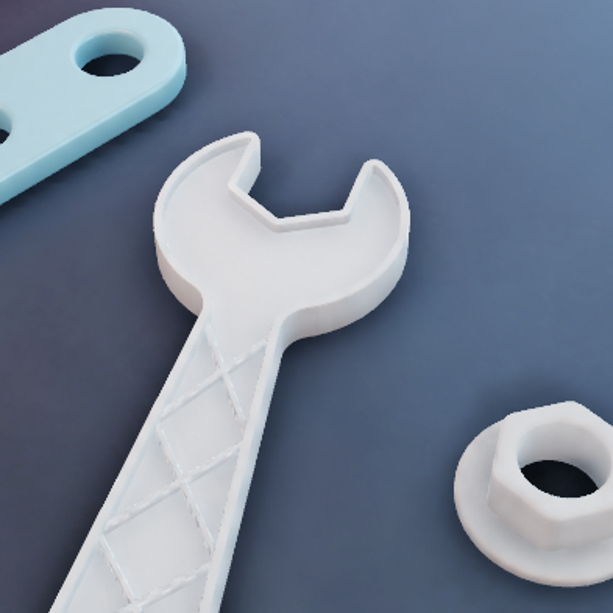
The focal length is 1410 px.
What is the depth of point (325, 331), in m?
0.257
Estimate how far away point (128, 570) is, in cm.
22.0
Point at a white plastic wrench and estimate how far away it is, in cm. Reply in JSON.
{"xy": [183, 543], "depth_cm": 22.3}
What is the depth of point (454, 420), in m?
0.243
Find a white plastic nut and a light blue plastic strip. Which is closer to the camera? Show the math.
White plastic nut: at (521, 517), depth ≈ 22.1 cm
Light blue plastic strip: at (74, 116), depth ≈ 29.0 cm
Compare the depths: 22.1 < 29.0
Closer to the camera: white plastic nut
